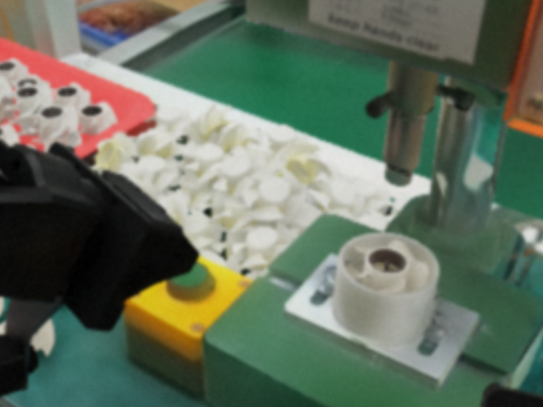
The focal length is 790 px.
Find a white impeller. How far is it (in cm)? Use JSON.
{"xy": [391, 283], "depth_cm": 44.0}
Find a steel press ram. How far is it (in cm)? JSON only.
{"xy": [401, 147], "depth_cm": 38.8}
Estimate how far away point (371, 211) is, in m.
0.64
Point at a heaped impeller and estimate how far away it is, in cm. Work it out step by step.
Position in the image: (273, 205)
Edges: (242, 196), (304, 196)
Apparent size = 304 - 242 = 62 px
Actual size ~ 4.6 cm
Distance = focal length * actual size / apparent size = 790 * 4.6 / 62 = 58.6 cm
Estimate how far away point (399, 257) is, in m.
0.45
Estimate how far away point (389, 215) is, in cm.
63.8
